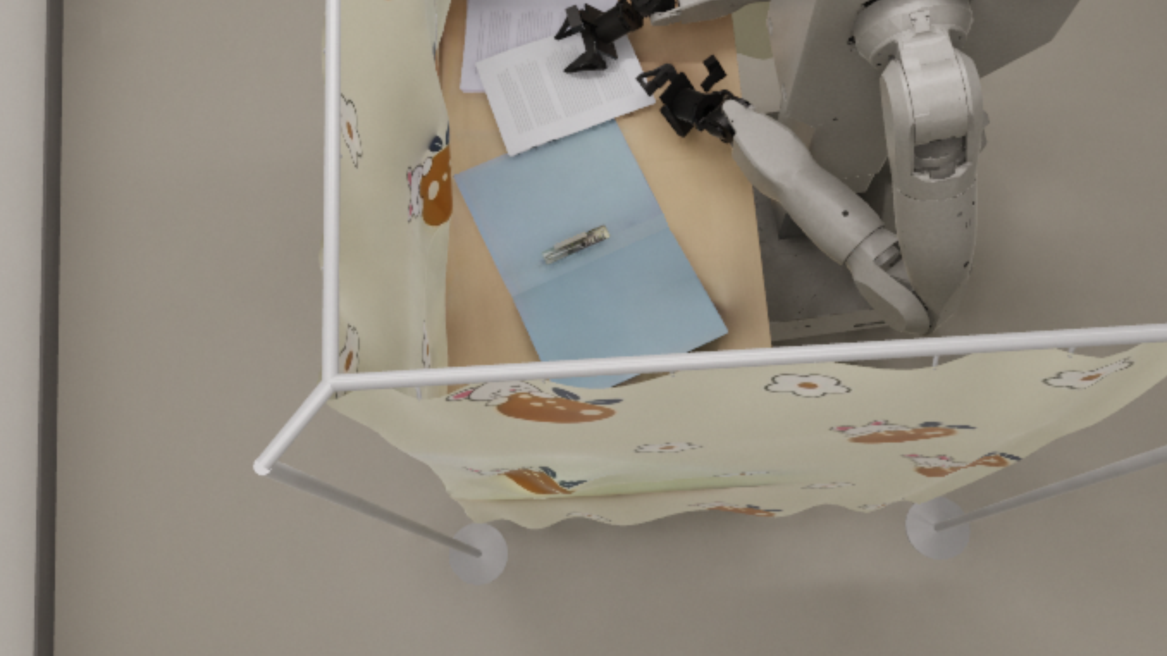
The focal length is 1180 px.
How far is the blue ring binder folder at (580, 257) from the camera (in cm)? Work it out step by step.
Physical size ≈ 31.9 cm
Edges: (509, 292), (665, 218)
Size in pixels = √((665 - 509)² + (292 - 218)²) = 173 px
Depth = focal length · physical size / size in pixels = 1180 · 31.9 / 173 = 217.6 cm
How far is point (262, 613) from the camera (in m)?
2.773
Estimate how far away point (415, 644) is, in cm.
271.2
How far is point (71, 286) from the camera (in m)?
3.094
